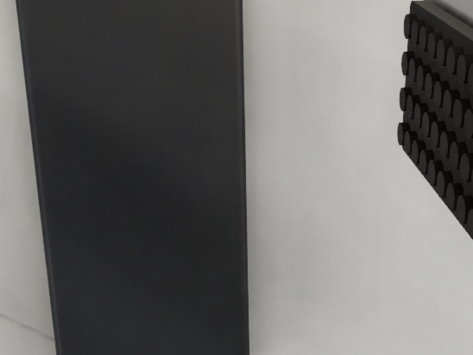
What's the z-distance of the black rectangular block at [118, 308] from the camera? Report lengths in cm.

16

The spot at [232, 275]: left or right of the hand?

right

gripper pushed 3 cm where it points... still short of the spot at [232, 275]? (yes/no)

No

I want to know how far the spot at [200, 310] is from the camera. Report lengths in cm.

16

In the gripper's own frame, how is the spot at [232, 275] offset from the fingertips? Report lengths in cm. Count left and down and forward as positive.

[-1, 4, 2]

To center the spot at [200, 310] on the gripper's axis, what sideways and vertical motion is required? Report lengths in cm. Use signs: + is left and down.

[-1, 5]

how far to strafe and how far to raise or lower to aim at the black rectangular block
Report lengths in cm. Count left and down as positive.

[1, 5]

